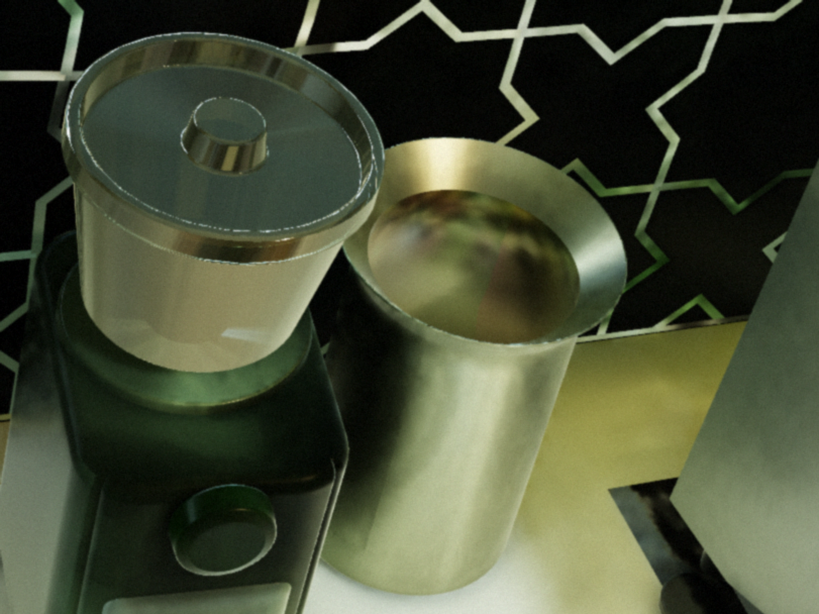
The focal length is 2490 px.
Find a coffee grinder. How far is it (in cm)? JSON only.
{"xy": [211, 470], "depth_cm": 97.1}
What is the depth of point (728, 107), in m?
1.237
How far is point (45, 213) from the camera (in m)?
1.104
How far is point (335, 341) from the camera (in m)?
1.116
